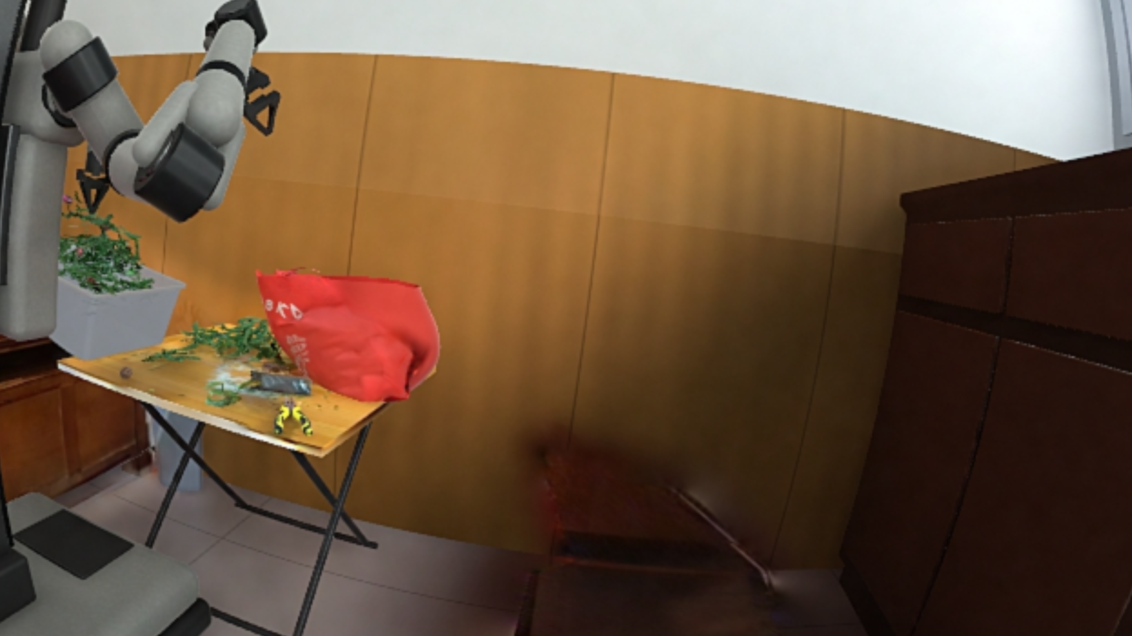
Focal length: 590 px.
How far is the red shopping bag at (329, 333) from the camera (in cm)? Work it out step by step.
Actual span ≈ 34.7 cm
Opposite edges: (269, 326), (439, 348)
Span in the image = √((439 − 269)² + (348 − 326)²) = 171 px
Distance from the camera = focal length × actual span ÷ span in the image = 590 × 34.7 ÷ 171 = 119.7 cm
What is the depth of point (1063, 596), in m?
0.44
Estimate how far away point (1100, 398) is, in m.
0.49
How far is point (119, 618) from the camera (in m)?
0.63
